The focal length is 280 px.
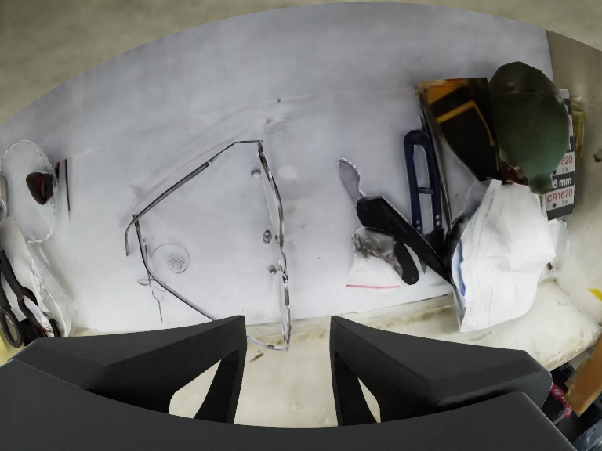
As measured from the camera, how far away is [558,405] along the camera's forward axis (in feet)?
1.595

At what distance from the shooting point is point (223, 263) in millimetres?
189

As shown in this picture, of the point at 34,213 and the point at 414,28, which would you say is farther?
the point at 34,213

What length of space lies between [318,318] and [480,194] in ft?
0.470

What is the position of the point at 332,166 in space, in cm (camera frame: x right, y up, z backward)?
(1.9, 3.6, -16.9)

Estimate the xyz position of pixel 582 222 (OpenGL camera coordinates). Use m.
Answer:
(0.223, 0.002, -0.146)

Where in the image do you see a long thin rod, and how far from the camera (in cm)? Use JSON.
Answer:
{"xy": [433, 148], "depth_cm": 15.4}

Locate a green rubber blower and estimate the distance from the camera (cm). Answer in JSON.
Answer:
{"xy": [532, 153], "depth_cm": 12.0}

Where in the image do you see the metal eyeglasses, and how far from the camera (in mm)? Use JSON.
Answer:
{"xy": [274, 200], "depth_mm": 134}

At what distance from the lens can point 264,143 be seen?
164 millimetres

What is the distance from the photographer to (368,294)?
200mm

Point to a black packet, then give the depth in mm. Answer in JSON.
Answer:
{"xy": [454, 114], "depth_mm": 129}

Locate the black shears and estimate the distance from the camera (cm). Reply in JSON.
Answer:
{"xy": [3, 312], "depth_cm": 16.2}

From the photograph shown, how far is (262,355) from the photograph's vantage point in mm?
190

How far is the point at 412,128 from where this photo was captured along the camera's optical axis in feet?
0.531

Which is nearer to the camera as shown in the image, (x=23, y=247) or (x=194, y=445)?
(x=194, y=445)

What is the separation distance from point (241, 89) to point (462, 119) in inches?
5.00

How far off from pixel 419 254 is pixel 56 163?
0.922ft

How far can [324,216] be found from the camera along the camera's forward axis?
7.08 inches

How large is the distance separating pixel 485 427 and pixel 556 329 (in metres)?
0.221

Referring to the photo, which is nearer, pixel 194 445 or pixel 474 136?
pixel 194 445

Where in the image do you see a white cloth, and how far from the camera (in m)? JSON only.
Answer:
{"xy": [495, 211], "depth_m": 0.143}

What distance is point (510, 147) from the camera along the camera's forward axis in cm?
13.0
